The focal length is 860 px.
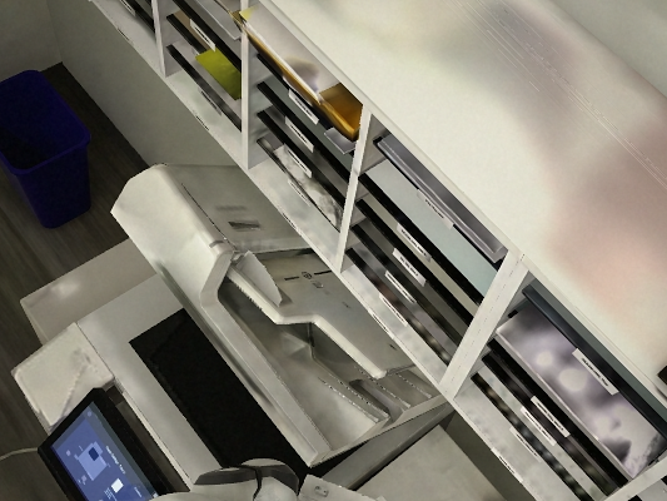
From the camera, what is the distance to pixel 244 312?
4.742 feet

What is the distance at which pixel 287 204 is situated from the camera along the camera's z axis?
1.395m

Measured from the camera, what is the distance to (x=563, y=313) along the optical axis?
956 millimetres

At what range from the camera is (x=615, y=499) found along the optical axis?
101.7 centimetres

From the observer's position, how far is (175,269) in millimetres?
1364

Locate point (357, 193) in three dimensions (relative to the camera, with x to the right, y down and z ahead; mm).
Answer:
(32, -77, 1156)

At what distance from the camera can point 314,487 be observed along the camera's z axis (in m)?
1.312

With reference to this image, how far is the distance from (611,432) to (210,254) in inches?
25.67

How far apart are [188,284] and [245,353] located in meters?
0.146

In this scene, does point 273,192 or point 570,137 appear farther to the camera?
point 273,192

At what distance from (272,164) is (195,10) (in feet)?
0.891

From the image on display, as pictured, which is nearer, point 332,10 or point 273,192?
point 332,10

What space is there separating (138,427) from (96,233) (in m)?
1.495

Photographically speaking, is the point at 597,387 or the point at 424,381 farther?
the point at 424,381

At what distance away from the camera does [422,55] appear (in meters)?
1.040

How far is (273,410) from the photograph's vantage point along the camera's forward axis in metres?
1.275

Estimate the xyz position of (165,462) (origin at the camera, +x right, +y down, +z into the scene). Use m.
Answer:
(-0.307, 0.389, 1.573)
